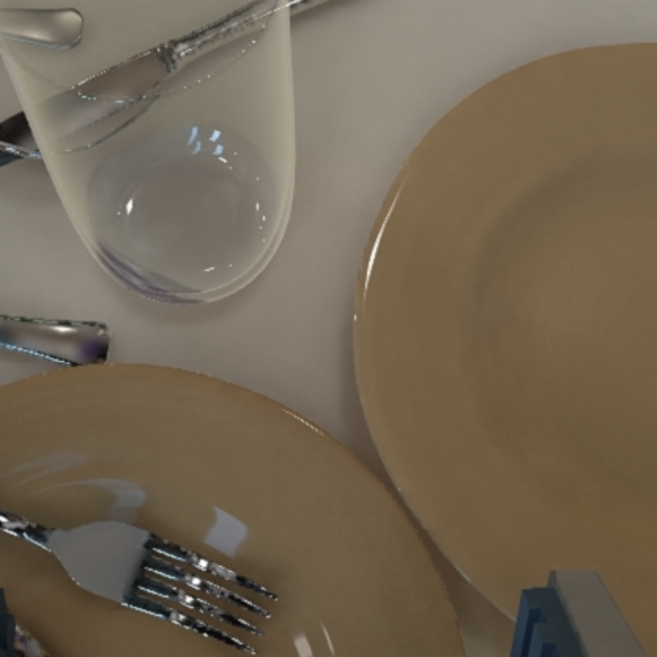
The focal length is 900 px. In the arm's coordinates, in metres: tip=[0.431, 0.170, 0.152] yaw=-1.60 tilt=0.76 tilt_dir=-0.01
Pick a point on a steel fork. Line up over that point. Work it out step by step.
Steel fork: at (120, 561)
Spot straight below the gripper: (271, 616)
Offset right in the image ≈ -0.050 m
Offset up in the image ≈ 0.018 m
Image right, in the arm's axes = (cos(yaw), sin(yaw)) = (cos(-1.60), sin(-1.60)) = (-0.029, -1.000)
Image up, in the arm's axes = (-sin(yaw), cos(yaw)) = (1.000, -0.029)
Move = offset right × image right + offset up × image up = -0.050 × (-0.029, -1.000) + 0.018 × (1.000, -0.029) = (0.019, 0.049) m
Goal = tip + move = (0.431, 0.170) + (0.019, 0.049) = (0.450, 0.219) m
Length of the move = √(0.019² + 0.049²) = 0.053 m
Lined up before the move (within 0.02 m)? 0.053 ≥ 0.02, so no
